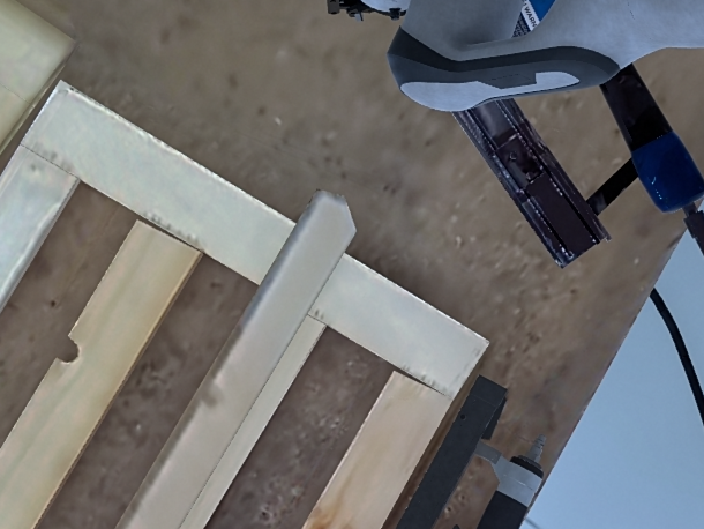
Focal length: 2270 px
Give me the difference in range between point (375, 277) and point (694, 14), the first being farther. Use feet. Answer in JSON.

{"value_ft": 2.1}

Give me the range from the camera to point (634, 116). Use feet. Answer in JSON.

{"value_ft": 7.7}

What's the camera depth reading for point (217, 405) (feet)? Answer in JSON.

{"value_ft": 7.7}

What's the camera's distance to point (74, 460) (feet)? Answer in JSON.

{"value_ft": 7.8}

